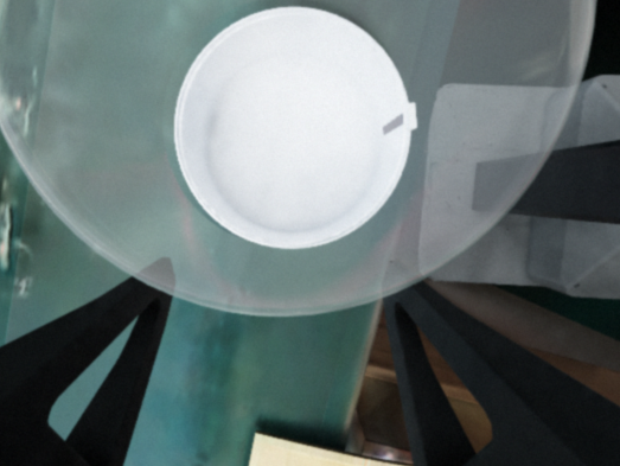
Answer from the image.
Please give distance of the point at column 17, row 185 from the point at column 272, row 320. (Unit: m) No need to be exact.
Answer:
0.29 meters
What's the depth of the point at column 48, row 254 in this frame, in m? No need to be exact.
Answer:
0.29 meters
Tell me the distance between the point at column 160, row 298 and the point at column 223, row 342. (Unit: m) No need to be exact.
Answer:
0.23 meters
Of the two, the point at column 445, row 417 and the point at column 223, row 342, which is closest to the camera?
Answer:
The point at column 445, row 417
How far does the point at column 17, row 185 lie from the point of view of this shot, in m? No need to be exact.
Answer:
0.28 meters
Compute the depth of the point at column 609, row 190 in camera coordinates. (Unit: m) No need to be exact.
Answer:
0.49 meters
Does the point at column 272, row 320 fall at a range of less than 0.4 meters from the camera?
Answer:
Yes
